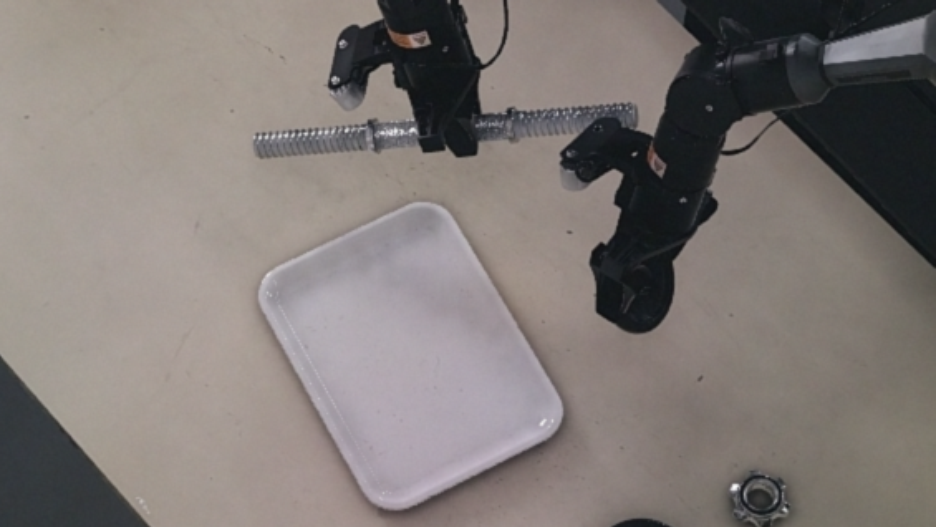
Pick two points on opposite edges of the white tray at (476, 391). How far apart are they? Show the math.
Actual size ≈ 19.8 cm
Opposite edges: (314, 406), (503, 302)
Size in the image = √((503 − 314)² + (406 − 302)²) = 216 px
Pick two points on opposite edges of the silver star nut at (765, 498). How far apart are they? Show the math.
Actual size ≈ 4.3 cm
Opposite edges: (735, 504), (783, 496)
Size in the image = √((783 − 735)² + (504 − 496)²) = 49 px
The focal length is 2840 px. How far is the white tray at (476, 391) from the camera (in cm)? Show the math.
Distance = focal length × actual size ÷ size in the image = 2840 × 19.8 ÷ 216 = 260.3 cm
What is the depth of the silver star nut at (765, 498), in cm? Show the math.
Distance = focal length × actual size ÷ size in the image = 2840 × 4.3 ÷ 49 = 249.2 cm
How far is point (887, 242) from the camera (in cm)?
263.0
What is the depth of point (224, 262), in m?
2.62
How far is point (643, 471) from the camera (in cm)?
253.7
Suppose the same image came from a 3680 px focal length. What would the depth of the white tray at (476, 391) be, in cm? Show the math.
Distance = focal length × actual size ÷ size in the image = 3680 × 19.8 ÷ 216 = 337.3 cm
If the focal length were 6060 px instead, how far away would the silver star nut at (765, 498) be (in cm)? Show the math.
Distance = focal length × actual size ÷ size in the image = 6060 × 4.3 ÷ 49 = 531.8 cm
